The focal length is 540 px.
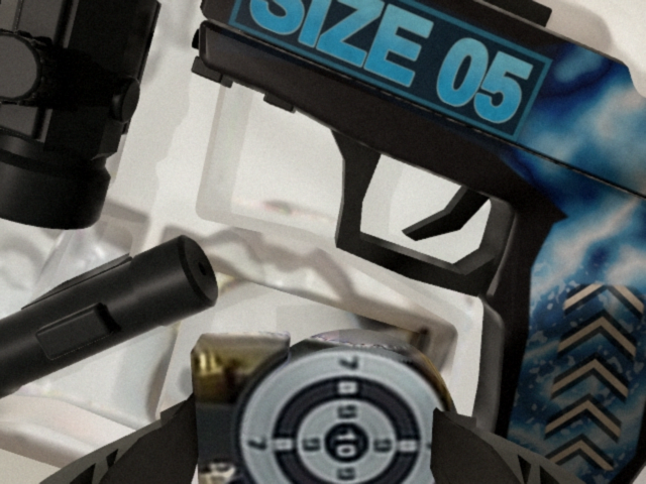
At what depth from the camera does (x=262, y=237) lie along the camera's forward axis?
0.132 meters

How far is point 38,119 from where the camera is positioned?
10.1 cm

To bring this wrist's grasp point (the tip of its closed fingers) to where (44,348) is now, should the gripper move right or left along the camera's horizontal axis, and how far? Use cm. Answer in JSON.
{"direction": "left", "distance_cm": 5.8}

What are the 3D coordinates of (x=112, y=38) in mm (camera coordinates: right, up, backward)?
(-41, 39, -104)

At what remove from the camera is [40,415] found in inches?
5.26

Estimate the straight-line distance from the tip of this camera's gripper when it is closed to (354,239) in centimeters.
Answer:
4.2

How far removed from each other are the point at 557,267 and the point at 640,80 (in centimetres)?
4.4

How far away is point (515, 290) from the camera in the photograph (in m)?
0.128

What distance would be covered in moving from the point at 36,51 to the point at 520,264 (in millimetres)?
109

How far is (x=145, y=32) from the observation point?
0.113 m

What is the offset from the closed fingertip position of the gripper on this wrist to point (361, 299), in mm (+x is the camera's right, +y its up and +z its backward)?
(9, 26, -14)

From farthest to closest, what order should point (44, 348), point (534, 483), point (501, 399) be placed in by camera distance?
point (501, 399), point (44, 348), point (534, 483)

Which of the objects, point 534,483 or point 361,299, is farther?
point 361,299

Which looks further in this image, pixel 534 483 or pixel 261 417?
pixel 261 417

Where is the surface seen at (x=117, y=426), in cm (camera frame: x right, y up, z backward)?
(-5.4, -4.8, -14.1)

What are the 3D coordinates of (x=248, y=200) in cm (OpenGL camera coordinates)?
(-2.0, 1.1, -14.3)

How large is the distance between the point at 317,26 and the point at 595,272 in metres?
0.086

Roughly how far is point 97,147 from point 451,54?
0.253 ft

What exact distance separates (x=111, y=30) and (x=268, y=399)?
8.0 cm

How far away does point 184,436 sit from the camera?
0.109 meters

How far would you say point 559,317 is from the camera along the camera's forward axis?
13.0cm

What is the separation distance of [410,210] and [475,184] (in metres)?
0.024

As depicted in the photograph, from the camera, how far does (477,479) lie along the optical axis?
0.306ft

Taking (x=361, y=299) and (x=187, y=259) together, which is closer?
(x=187, y=259)

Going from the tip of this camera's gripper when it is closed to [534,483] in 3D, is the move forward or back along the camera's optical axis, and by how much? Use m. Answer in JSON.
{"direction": "back", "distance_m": 0.039}

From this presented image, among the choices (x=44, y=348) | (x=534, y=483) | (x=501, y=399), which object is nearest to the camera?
(x=534, y=483)

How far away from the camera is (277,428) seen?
0.375 ft
